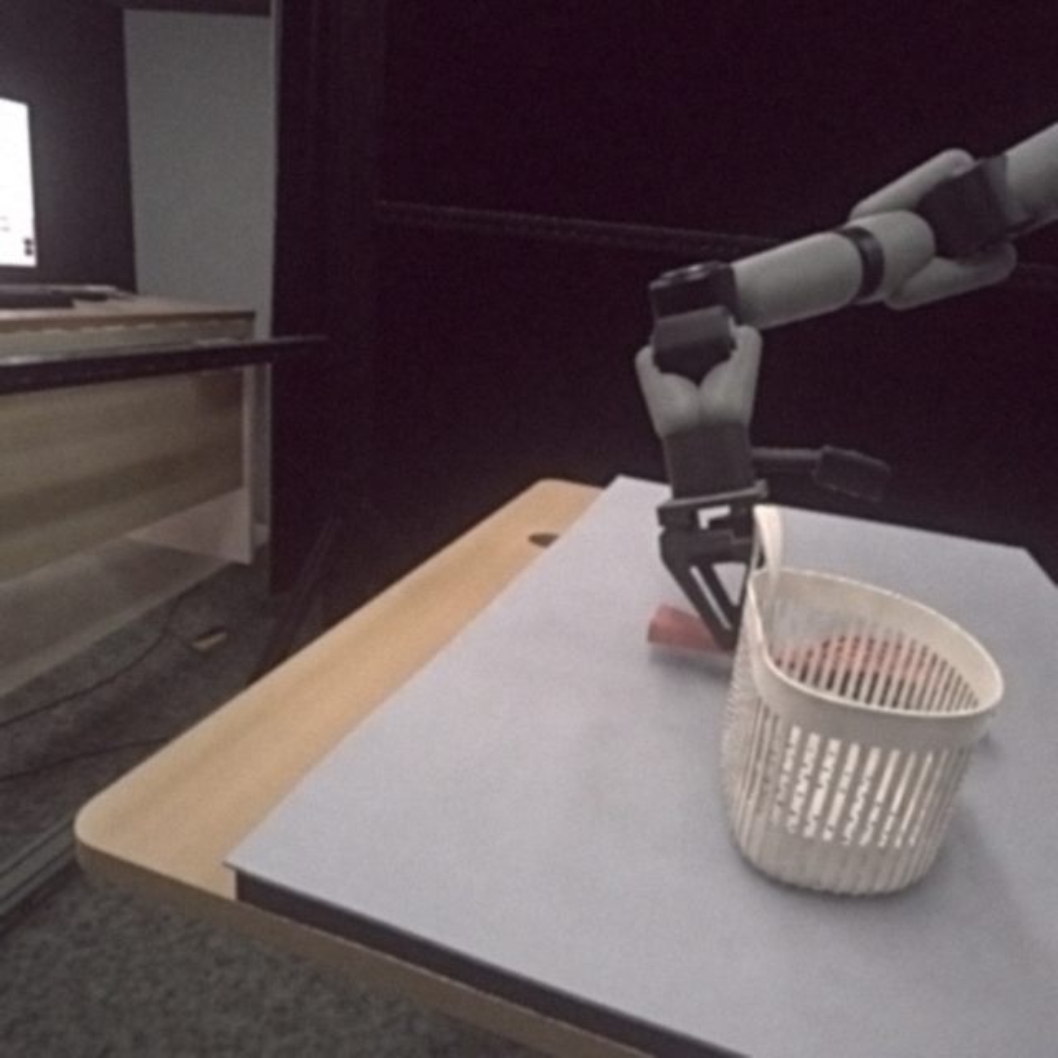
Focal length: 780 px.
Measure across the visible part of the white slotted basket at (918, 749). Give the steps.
True size ≈ 12.3 cm
Edges: (730, 689), (986, 726)
Size in pixels = √((986 − 730)² + (726 − 689)²) = 259 px
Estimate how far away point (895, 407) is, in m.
1.706
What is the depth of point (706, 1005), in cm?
29.6
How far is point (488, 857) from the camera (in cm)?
35.7
